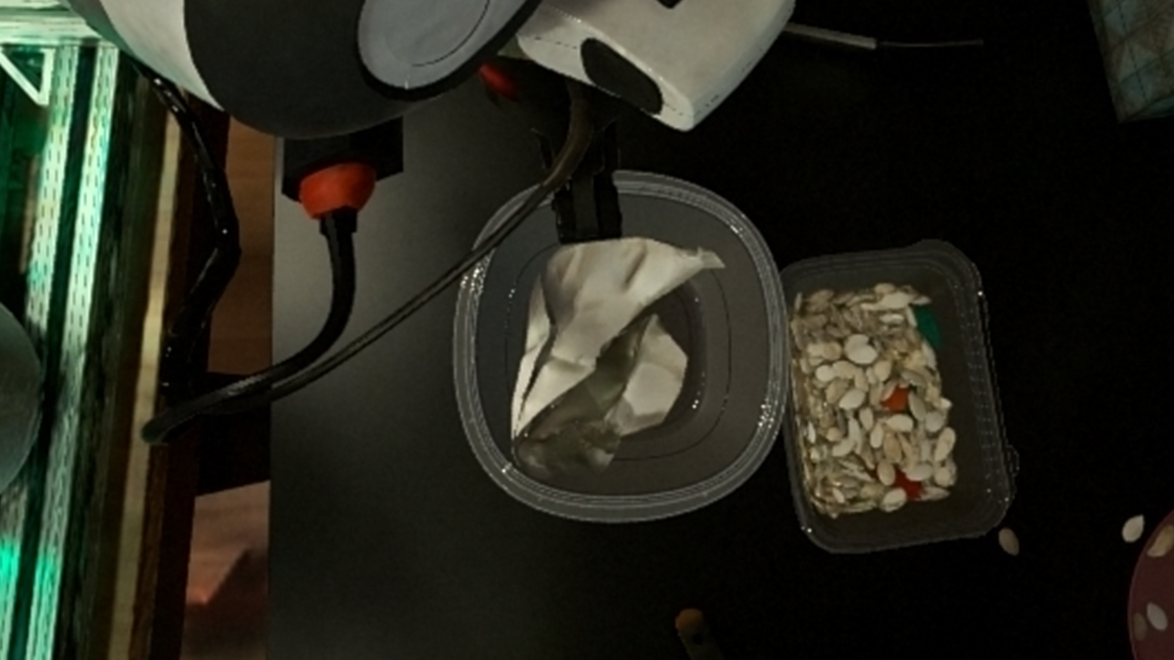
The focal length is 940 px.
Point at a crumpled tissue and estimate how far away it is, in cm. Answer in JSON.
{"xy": [579, 295], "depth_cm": 52.1}
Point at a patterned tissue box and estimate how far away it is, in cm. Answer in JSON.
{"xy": [1172, 25], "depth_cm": 62.1}
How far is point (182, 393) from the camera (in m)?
0.310
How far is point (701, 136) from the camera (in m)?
0.679
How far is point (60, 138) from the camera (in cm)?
55.1
